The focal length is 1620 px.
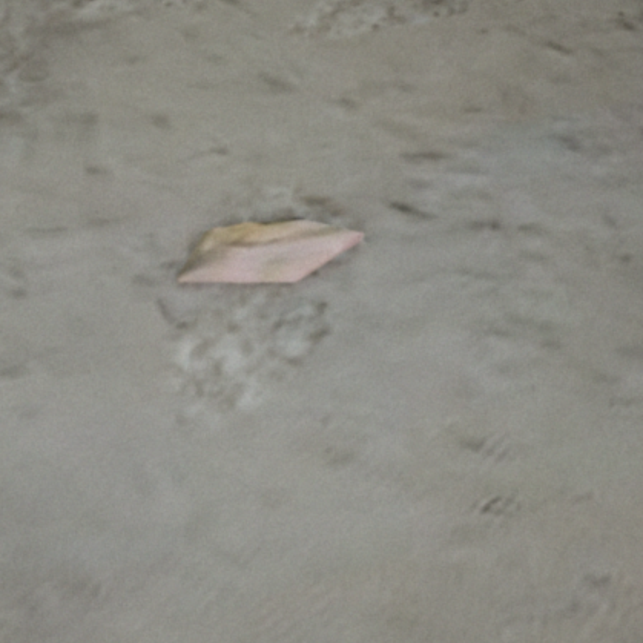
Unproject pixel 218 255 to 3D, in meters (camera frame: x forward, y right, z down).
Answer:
(0.889, -0.057, -0.036)

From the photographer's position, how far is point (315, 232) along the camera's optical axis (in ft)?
2.96

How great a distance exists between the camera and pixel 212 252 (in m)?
0.89

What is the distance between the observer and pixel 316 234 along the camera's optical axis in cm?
90.1

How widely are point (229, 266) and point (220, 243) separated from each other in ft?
0.06

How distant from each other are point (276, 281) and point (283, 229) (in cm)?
3.4

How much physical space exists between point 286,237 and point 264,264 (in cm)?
2.3

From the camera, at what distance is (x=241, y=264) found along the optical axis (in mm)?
886

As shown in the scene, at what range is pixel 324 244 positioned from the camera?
89.6 cm

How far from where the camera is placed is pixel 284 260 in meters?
0.89

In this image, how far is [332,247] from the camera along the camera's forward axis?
2.939ft

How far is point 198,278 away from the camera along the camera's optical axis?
0.88m

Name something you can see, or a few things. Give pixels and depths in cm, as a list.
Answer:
- flat pale pink scrap (257, 247): 89.5 cm

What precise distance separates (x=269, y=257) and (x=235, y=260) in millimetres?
19

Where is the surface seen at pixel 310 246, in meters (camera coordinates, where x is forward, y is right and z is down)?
(0.895, -0.006, -0.042)
